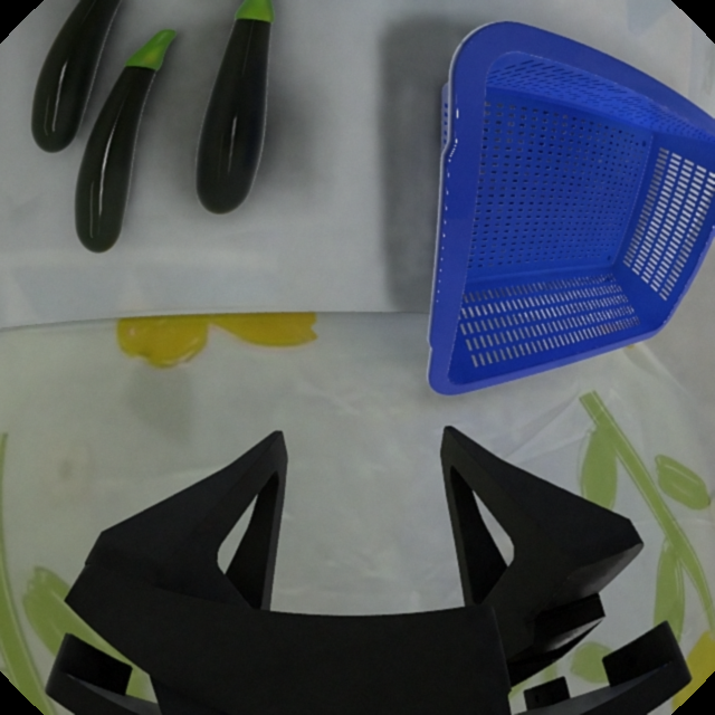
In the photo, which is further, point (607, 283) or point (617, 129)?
point (607, 283)

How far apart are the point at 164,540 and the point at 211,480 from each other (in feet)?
0.08

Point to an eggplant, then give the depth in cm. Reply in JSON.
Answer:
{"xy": [92, 228], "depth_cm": 16.6}

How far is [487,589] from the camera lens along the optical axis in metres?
0.08

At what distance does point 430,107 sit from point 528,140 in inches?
3.77

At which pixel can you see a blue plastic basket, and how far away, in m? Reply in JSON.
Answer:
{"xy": [572, 87], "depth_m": 0.136}

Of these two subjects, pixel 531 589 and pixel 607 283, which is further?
pixel 607 283

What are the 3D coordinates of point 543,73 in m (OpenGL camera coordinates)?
(0.111, 0.170, -0.120)

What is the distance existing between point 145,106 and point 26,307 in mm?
255

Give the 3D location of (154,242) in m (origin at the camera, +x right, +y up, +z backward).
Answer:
(-0.173, 0.098, -0.230)

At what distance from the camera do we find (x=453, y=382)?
27.2cm

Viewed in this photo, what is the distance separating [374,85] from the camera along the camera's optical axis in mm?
178

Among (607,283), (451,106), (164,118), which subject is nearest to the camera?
(451,106)

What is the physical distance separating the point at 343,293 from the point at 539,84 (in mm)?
254

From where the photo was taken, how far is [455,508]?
3.78 inches

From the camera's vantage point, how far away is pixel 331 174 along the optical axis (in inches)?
8.92

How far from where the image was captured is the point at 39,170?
0.472 ft

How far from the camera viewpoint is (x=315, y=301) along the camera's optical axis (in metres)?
0.32

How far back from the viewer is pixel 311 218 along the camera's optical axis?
0.825 ft
